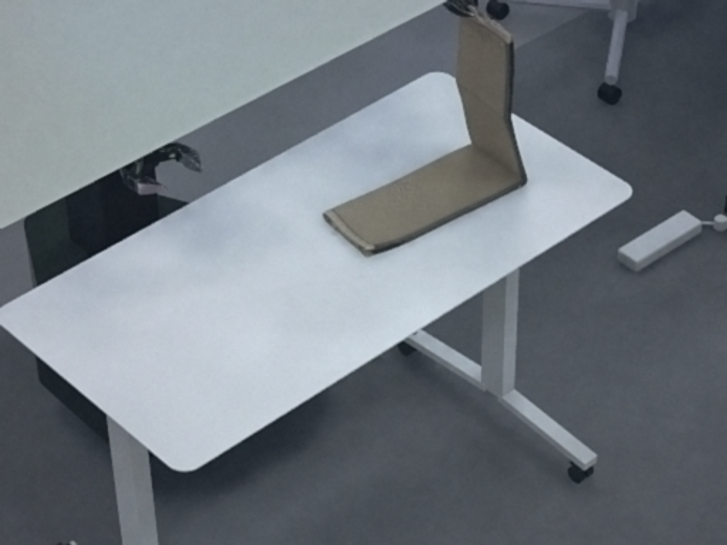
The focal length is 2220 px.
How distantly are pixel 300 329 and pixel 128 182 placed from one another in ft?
1.430

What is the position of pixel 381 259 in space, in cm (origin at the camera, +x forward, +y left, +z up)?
(438.5, -3.5, 2.7)

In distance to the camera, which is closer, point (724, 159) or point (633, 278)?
point (633, 278)

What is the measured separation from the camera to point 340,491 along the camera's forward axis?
16.385 feet

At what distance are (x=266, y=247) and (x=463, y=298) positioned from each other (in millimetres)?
420

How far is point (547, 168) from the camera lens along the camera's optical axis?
4601mm

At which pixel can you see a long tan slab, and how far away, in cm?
(379, 229), 444.2 cm

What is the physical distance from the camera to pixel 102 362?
4.167 metres

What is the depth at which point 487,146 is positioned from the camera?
4.589 m

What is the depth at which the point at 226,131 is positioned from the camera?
19.712ft

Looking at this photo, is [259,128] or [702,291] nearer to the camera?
[702,291]

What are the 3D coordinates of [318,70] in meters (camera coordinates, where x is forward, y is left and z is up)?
(6.223, 0.126, 0.568)

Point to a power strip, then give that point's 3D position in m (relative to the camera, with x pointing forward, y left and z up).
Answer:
(639, 250), at (5.570, -0.694, 0.055)

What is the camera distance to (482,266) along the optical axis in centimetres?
436.4

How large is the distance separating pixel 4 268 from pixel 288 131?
0.904 m

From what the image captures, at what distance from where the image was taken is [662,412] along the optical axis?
518.9 centimetres

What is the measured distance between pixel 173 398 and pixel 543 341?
59.28 inches

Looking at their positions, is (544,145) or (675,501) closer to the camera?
(544,145)

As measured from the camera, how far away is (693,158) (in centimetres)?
592.1
